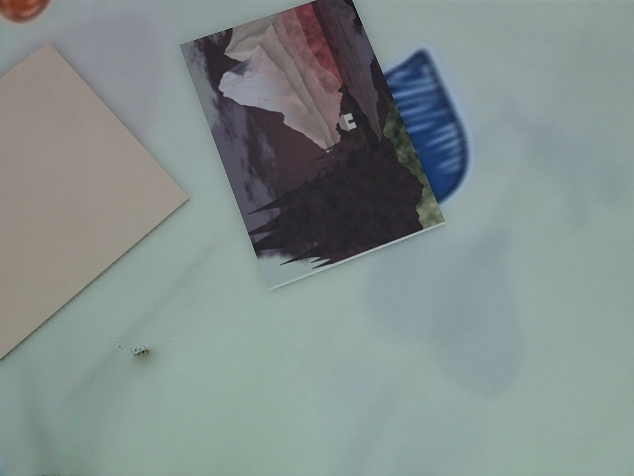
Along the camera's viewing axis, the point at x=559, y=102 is 230 mm out.
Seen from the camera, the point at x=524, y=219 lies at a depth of 221 mm.
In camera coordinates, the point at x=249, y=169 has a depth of 216 mm.
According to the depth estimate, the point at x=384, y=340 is 210 mm from the camera.
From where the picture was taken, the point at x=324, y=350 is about 209 mm away.
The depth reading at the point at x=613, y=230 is 222 mm.
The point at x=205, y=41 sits 224 mm from the camera.
